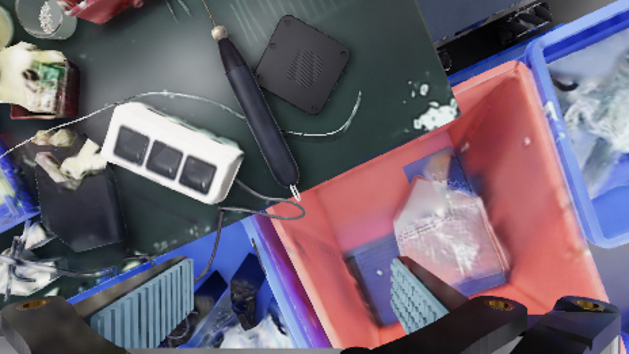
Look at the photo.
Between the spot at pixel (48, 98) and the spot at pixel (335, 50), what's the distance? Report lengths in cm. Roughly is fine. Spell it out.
thirty-eight centimetres
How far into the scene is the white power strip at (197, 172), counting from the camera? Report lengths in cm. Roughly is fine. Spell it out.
forty-three centimetres
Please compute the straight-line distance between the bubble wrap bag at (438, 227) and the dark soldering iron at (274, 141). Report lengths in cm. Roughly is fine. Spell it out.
fifty-four centimetres
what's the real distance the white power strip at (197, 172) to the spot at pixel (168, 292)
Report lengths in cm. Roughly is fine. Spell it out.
thirty-three centimetres
